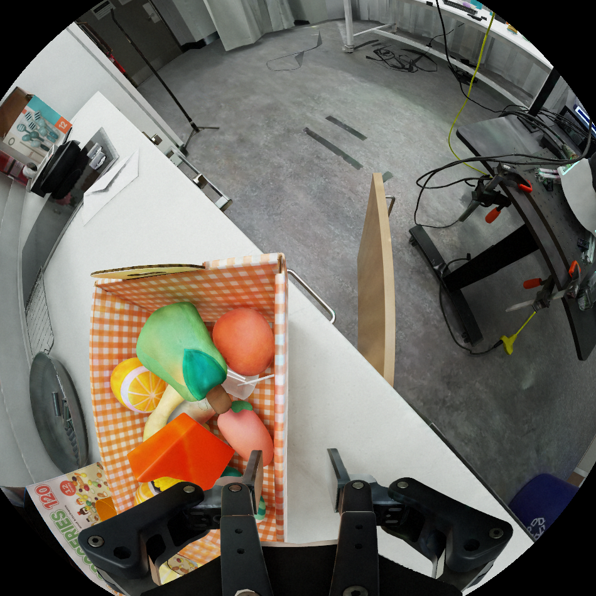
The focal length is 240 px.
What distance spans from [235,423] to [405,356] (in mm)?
1000

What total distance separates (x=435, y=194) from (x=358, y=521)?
1420mm

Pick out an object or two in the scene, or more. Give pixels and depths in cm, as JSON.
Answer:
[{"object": "cabinet door", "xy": [377, 291], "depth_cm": 48.1}, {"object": "orange angular block", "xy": [181, 449], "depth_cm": 13.9}, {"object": "green toy food", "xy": [179, 335], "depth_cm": 15.0}, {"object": "reddish-orange toy fruit", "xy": [239, 326], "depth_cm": 17.0}]

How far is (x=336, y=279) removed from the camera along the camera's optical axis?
3.617 ft

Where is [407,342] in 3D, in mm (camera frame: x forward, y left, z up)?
(1002, -500, -203)

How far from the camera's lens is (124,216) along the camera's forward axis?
294 mm

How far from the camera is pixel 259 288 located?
16.0cm

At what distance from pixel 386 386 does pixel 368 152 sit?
1401mm

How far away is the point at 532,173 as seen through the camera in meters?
0.304

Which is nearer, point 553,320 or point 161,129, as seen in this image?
point 553,320

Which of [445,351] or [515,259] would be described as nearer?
[515,259]

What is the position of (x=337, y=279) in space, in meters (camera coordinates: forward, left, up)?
(1.102, -0.184, 0.087)

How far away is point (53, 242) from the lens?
1.093 feet

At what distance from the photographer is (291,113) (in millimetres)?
1336

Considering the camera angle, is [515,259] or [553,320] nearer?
[515,259]

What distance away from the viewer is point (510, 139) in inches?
13.20

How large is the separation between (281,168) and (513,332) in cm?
159.0

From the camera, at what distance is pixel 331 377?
210 millimetres
